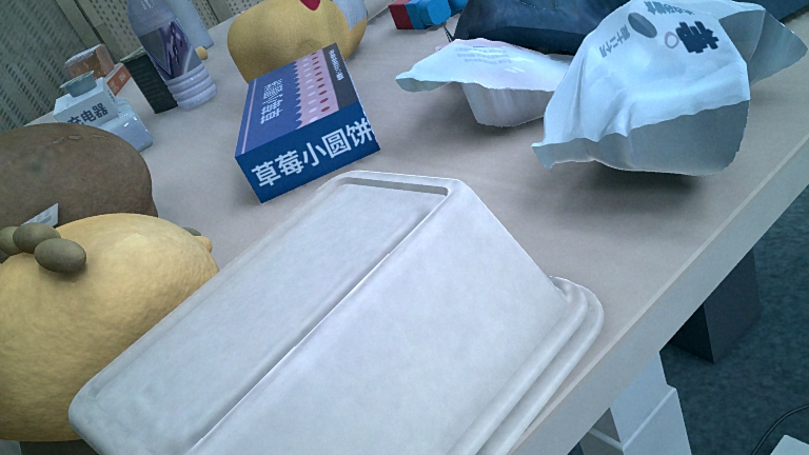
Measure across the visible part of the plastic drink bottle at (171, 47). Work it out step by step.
Physical size ≈ 5.2 cm
Edge pixels: (151, 59), (188, 39)
Size in the image = √((188 - 151)² + (59 - 39)²) = 42 px
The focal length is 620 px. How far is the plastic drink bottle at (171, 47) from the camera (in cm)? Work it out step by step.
Distance = focal length · physical size / size in the image = 620 · 5.2 / 42 = 76.8 cm
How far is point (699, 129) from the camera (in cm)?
23.5
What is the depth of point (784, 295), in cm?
114.6
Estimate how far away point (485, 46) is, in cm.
40.6
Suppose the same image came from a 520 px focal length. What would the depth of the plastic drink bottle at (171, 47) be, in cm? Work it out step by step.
Distance = focal length · physical size / size in the image = 520 · 5.2 / 42 = 64.4 cm
